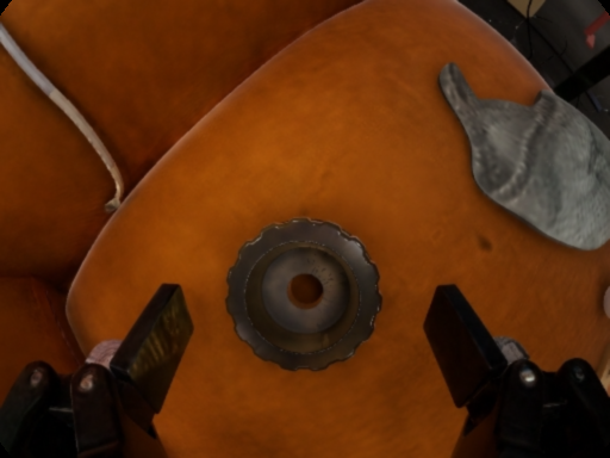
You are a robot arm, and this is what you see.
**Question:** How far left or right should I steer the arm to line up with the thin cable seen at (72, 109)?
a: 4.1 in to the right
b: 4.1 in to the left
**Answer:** b: 4.1 in to the left

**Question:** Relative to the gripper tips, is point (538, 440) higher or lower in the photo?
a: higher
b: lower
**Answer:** b: lower

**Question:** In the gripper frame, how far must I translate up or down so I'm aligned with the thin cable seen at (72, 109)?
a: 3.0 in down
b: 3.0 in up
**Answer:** b: 3.0 in up

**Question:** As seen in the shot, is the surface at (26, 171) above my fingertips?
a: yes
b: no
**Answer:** a: yes

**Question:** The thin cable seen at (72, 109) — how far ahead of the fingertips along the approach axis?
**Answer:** 0.5 in

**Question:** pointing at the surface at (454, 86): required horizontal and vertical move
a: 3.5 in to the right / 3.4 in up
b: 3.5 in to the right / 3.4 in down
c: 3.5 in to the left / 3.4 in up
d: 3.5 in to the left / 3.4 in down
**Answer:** a: 3.5 in to the right / 3.4 in up

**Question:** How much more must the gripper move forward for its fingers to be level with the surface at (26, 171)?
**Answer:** 0.3 in

